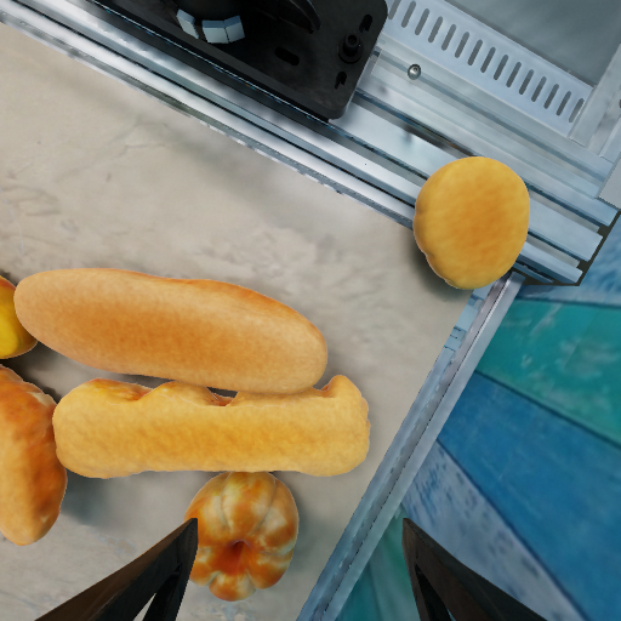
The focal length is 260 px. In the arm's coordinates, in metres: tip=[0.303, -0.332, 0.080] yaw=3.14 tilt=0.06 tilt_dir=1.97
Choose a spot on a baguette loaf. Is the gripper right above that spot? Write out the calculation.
Baguette loaf: pixel (167, 343)
Spot straight below the gripper: (301, 441)
Offset right in the picture ≈ -0.080 m
Offset up in the picture ≈ 0.071 m
Picture right, in the arm's axes = (cos(yaw), sin(yaw)) = (cos(3.14), sin(3.14)) = (-1.000, 0.002)
Picture up, in the arm's axes = (-sin(yaw), cos(yaw)) = (-0.002, -1.000)
Move = offset right · picture right + offset up · picture up = -0.080 · (-1.000, 0.002) + 0.071 · (-0.002, -1.000) = (0.080, -0.071) m
Goal = tip + move = (0.303, -0.332) + (0.080, -0.071) = (0.383, -0.403) m
Distance to move = √(0.080² + (-0.071)²) = 0.107 m
Lined up (within 0.02 m)? 0.107 ≥ 0.02, so no
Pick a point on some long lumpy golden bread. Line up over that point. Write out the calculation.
Long lumpy golden bread: pixel (134, 434)
Spot straight below the gripper: (301, 441)
Offset right in the picture ≈ -0.110 m
Offset up in the picture ≈ 0.009 m
Picture right, in the arm's axes = (cos(yaw), sin(yaw)) = (cos(3.14), sin(3.14)) = (-1.000, 0.002)
Picture up, in the arm's axes = (-sin(yaw), cos(yaw)) = (-0.002, -1.000)
Move = offset right · picture right + offset up · picture up = -0.110 · (-1.000, 0.002) + 0.009 · (-0.002, -1.000) = (0.110, -0.009) m
Goal = tip + move = (0.303, -0.332) + (0.110, -0.009) = (0.413, -0.341) m
Distance to move = √(0.110² + (-0.009)²) = 0.110 m
Lined up before the move (within 0.02 m)? 0.110 ≥ 0.02, so no
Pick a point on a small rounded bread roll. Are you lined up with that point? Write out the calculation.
Small rounded bread roll: pixel (471, 217)
Spot straight below the gripper: (301, 441)
Offset right in the picture ≈ 0.105 m
Offset up in the picture ≈ 0.147 m
Picture right, in the arm's axes = (cos(yaw), sin(yaw)) = (cos(3.14), sin(3.14)) = (-1.000, 0.002)
Picture up, in the arm's axes = (-sin(yaw), cos(yaw)) = (-0.002, -1.000)
Move = offset right · picture right + offset up · picture up = 0.105 · (-1.000, 0.002) + 0.147 · (-0.002, -1.000) = (-0.105, -0.147) m
Goal = tip + move = (0.303, -0.332) + (-0.105, -0.147) = (0.198, -0.479) m
Distance to move = √((-0.105)² + (-0.147)²) = 0.181 m
Lined up (within 0.02 m)? 0.181 ≥ 0.02, so no
